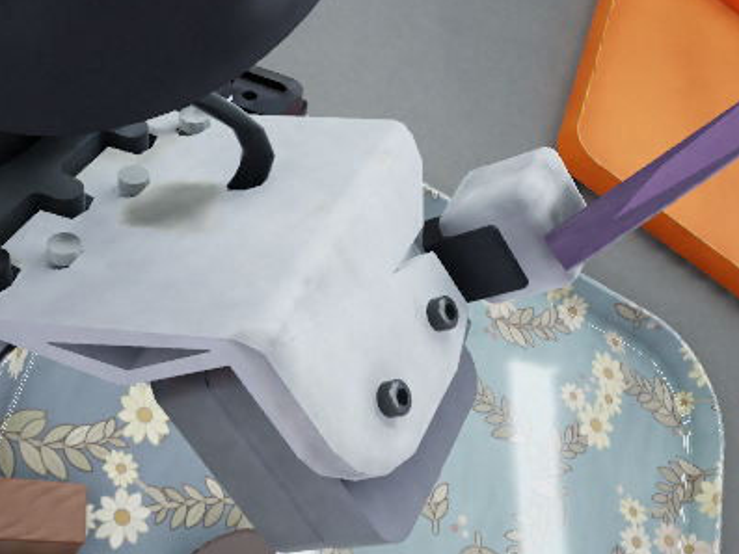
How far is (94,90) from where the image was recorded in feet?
0.382

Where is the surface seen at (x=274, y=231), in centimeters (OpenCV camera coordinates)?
(-1.4, -0.7, 17.7)

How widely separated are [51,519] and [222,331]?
21.6 centimetres

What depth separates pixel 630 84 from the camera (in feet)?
2.058

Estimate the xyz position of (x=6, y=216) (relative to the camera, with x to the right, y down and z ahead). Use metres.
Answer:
(-0.057, -0.009, 0.190)

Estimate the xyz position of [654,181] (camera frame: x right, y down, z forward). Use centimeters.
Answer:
(4.2, -1.4, 18.0)

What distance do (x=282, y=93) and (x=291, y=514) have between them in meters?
0.104

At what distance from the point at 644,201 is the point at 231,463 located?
0.238 ft

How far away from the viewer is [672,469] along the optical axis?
0.517 m

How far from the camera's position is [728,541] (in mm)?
528

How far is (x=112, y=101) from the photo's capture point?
119 mm

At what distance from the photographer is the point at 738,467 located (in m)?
0.551

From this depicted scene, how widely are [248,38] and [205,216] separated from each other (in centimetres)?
6.5

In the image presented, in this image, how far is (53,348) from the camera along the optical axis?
0.174 m

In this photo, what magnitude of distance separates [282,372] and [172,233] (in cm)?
3.6

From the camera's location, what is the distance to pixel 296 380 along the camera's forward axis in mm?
161

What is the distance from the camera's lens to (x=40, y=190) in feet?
0.641

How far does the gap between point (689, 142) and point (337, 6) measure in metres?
0.377
